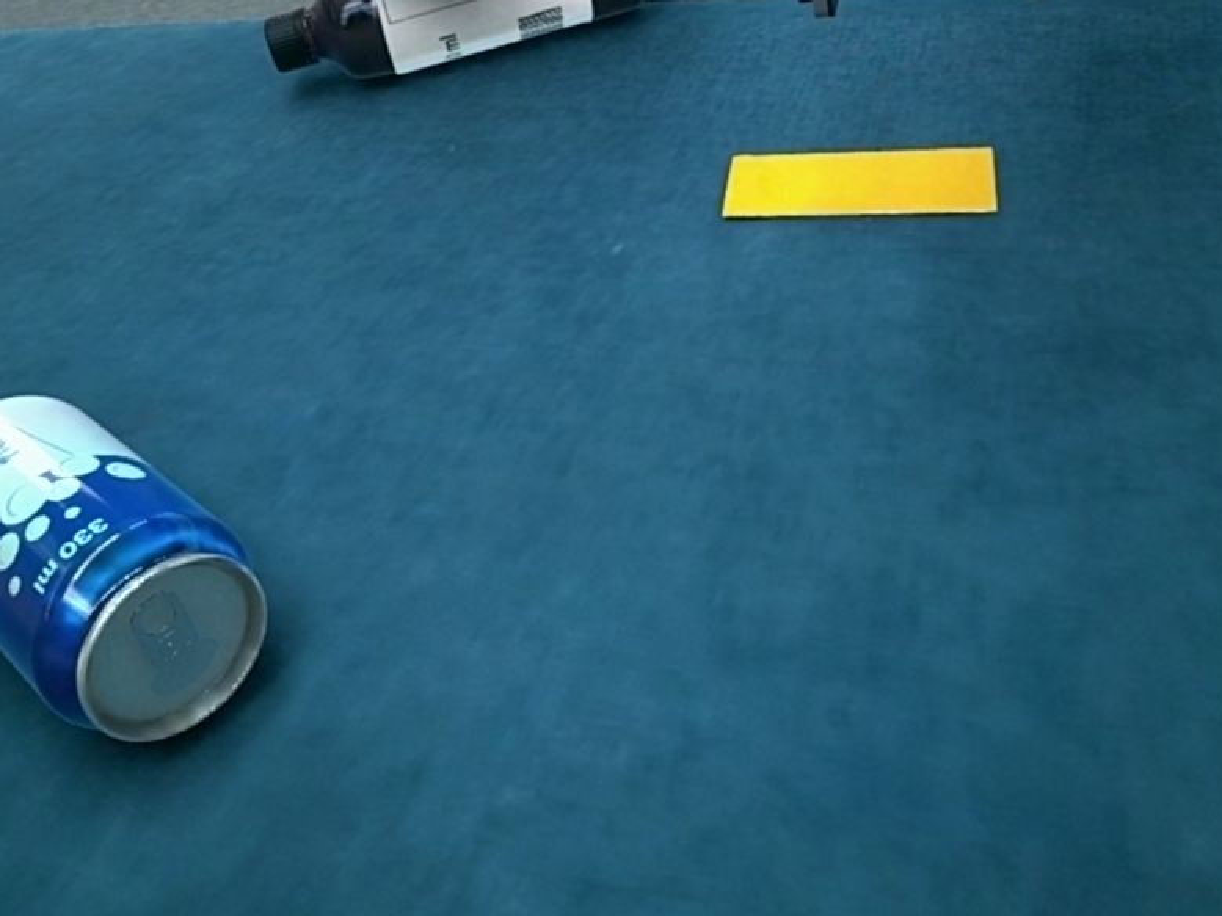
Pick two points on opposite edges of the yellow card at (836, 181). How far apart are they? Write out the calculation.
True span ≈ 10.4 cm
Opposite edges: (728, 184), (994, 179)
Apparent span = √((994 - 728)² + (184 - 179)²) = 266 px
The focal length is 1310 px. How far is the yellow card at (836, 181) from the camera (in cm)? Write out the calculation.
Distance = focal length × true span / apparent span = 1310 × 10.4 / 266 = 51.2 cm
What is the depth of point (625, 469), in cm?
41.7
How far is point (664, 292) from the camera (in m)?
0.490
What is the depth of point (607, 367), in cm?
46.1
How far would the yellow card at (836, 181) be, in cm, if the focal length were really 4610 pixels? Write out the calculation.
Distance = focal length × true span / apparent span = 4610 × 10.4 / 266 = 180.2 cm
